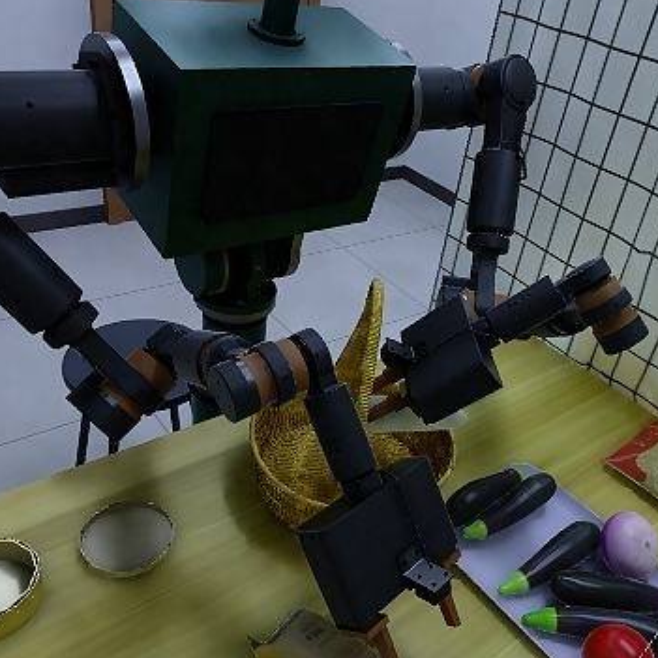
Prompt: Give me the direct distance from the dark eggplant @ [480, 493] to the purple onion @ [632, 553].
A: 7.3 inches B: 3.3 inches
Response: A: 7.3 inches

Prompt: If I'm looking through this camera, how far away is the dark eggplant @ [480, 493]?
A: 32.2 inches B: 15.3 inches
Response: A: 32.2 inches

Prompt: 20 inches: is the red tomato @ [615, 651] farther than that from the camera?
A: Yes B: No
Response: A: Yes

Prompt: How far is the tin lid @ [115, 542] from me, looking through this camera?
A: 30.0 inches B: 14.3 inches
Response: A: 30.0 inches

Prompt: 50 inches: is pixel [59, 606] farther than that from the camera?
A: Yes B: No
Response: B: No

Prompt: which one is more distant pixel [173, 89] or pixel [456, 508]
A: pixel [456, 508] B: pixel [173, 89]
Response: A: pixel [456, 508]

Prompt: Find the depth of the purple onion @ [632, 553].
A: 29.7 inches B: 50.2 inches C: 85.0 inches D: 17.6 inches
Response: A: 29.7 inches

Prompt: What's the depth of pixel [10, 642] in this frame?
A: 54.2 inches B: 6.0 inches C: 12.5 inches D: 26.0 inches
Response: D: 26.0 inches

